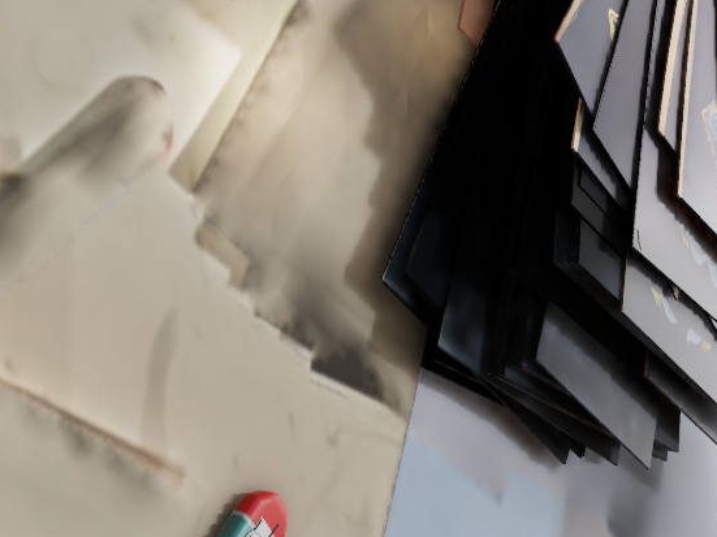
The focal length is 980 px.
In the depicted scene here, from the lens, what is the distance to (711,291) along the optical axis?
768mm

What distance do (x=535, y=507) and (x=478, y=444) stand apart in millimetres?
100

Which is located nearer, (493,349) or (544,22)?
(493,349)

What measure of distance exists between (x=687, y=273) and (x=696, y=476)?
1.279 ft

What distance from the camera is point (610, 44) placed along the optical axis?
0.667m

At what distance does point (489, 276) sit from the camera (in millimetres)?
694

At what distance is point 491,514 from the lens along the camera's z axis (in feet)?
2.456

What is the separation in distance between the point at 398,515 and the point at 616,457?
0.240 metres

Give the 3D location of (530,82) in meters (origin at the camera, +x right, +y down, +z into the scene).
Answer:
(0.134, -0.145, 0.757)

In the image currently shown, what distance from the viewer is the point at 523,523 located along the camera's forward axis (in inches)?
30.77

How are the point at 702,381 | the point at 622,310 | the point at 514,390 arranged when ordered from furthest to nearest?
1. the point at 702,381
2. the point at 514,390
3. the point at 622,310

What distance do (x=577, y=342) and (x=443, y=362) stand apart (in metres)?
0.106

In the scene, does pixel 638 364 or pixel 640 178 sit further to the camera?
pixel 638 364

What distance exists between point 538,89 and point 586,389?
0.760 feet

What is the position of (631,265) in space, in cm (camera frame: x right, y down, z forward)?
(19.2, -0.2, 68.0)

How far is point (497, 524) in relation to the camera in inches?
29.70

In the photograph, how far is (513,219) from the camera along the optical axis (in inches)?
28.20

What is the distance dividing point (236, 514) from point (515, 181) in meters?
0.327

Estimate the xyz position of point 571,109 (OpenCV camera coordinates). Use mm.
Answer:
(151, -112, 688)

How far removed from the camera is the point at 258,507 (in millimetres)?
557

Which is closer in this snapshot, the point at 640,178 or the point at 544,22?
the point at 640,178

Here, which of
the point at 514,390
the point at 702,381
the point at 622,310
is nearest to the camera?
the point at 622,310

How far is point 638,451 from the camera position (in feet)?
2.550
